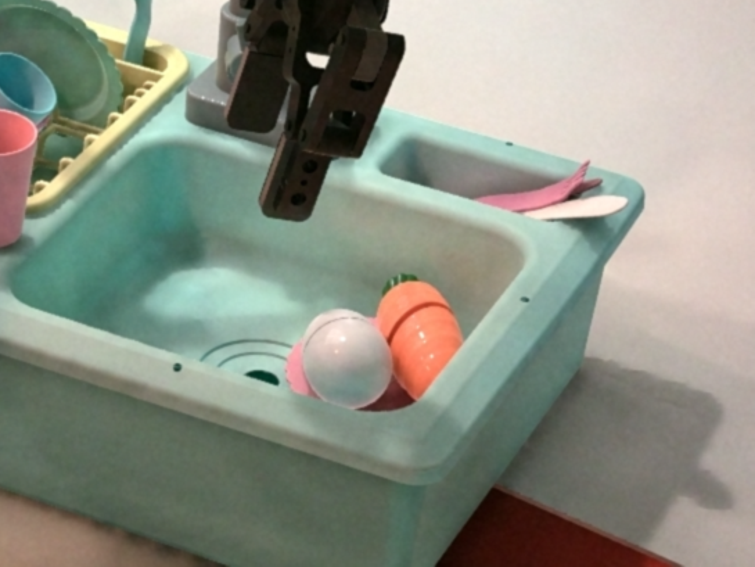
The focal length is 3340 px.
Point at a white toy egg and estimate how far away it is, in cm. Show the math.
Pixel: (349, 363)
Edge pixels: (302, 359), (391, 359)
Span in the image = 391 - 302 = 89 px
Actual span ≈ 4.1 cm
Distance from the camera = focal length * actual span / span in the image = 3340 * 4.1 / 89 = 153.9 cm
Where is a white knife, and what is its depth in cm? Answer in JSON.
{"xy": [549, 214], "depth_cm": 158.1}
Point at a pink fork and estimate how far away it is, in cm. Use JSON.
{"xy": [563, 192], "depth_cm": 159.2}
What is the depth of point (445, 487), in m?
1.48
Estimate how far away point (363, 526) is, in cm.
145.3
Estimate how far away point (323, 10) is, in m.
1.33
